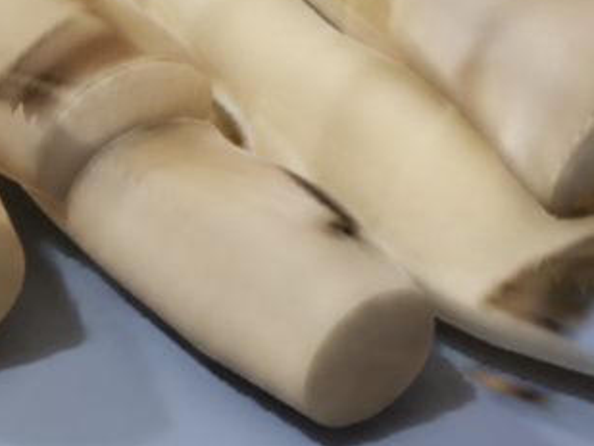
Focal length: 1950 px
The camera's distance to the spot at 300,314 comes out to 201 mm.
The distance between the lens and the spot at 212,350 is 211 mm.
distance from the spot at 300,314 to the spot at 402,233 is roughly 21 mm
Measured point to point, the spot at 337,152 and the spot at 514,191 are 22 mm apart.
